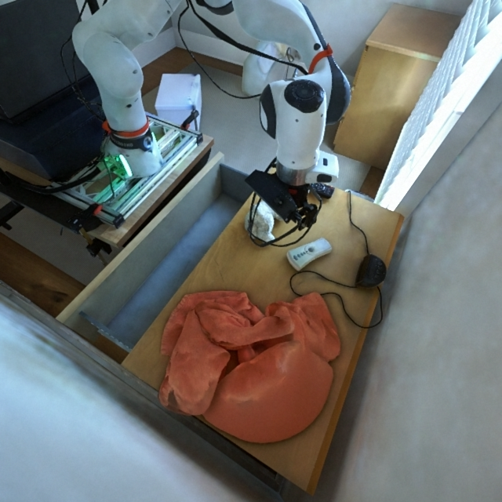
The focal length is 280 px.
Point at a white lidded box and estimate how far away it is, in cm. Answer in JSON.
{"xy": [171, 94], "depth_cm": 218.0}
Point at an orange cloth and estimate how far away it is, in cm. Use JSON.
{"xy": [199, 339], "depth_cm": 59.7}
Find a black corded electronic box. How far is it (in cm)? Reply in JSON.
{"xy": [375, 272], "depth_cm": 75.2}
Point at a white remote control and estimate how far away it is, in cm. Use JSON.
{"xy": [318, 246], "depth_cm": 80.1}
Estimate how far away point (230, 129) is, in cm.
236.8
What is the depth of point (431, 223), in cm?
72.8
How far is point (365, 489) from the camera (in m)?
0.453
